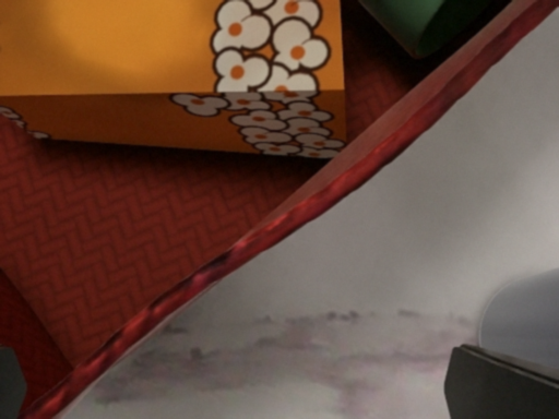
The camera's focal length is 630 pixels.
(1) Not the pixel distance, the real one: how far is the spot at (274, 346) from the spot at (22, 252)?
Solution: 14.2 cm
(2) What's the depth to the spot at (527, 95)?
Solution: 35.4 cm
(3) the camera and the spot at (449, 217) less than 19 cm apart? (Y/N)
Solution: N
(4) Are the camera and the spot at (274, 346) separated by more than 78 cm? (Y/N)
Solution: N
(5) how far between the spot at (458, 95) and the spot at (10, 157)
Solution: 25.9 cm
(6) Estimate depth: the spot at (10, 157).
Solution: 34.6 cm
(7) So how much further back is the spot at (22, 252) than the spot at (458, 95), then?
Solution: 15.9 cm
